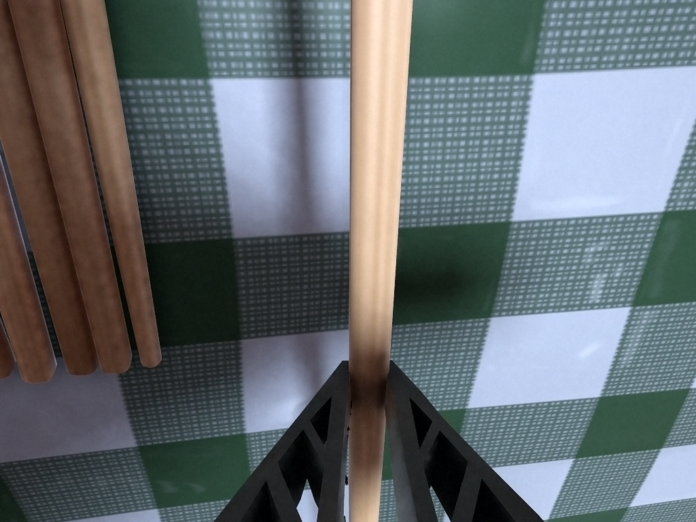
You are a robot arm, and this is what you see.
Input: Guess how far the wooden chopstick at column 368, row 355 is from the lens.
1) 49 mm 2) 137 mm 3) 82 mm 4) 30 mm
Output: 3)
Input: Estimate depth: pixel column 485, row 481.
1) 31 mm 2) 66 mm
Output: 2)
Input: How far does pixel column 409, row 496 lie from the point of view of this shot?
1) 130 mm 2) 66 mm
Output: 2)
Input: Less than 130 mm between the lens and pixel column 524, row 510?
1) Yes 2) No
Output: 1)
